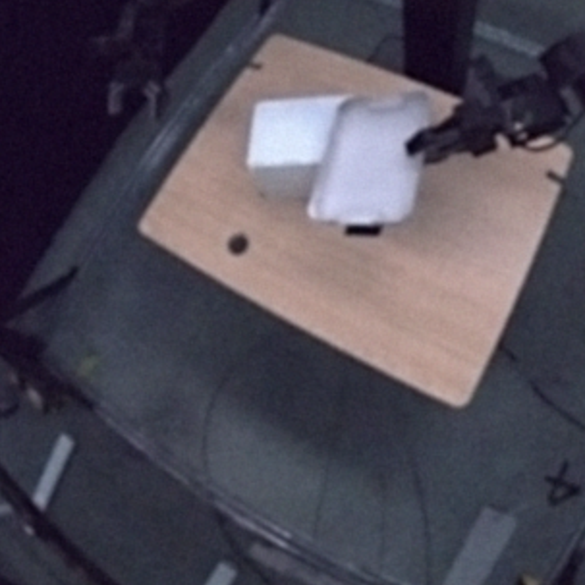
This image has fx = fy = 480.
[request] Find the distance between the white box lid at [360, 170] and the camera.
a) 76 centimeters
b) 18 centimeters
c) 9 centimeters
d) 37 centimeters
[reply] a)
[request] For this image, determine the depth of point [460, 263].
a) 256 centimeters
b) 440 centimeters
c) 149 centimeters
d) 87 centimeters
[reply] d)
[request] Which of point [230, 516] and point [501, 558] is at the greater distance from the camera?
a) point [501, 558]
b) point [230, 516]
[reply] b)
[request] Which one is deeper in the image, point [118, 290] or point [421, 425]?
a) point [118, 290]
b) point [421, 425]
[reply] a)
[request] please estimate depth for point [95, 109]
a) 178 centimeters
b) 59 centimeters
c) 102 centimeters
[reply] a)
